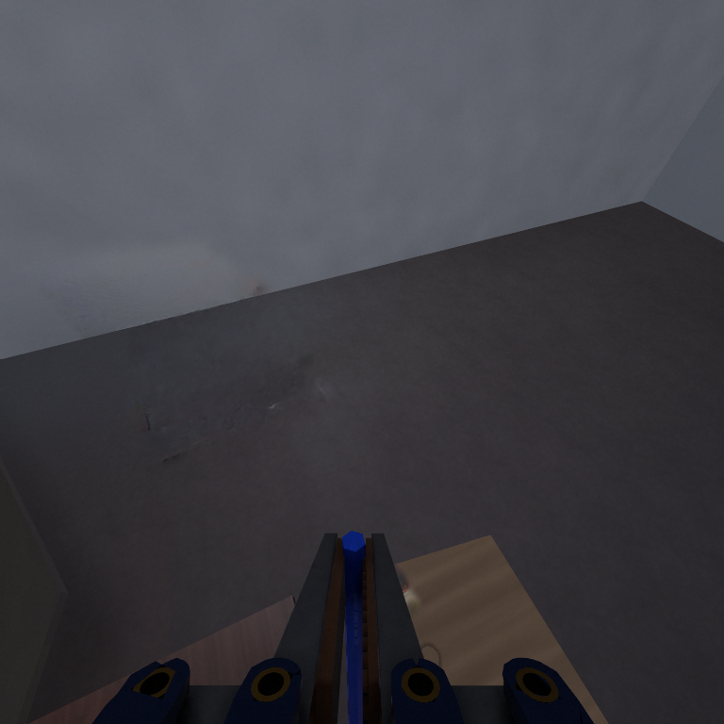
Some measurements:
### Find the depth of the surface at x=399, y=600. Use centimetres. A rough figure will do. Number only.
8

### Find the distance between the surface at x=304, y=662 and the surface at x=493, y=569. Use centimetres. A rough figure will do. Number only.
68

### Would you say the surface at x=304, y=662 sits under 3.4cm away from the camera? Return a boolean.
False

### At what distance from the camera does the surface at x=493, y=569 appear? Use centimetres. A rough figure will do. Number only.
61

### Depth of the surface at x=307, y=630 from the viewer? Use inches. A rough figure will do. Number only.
3

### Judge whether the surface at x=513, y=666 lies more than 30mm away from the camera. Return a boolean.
True

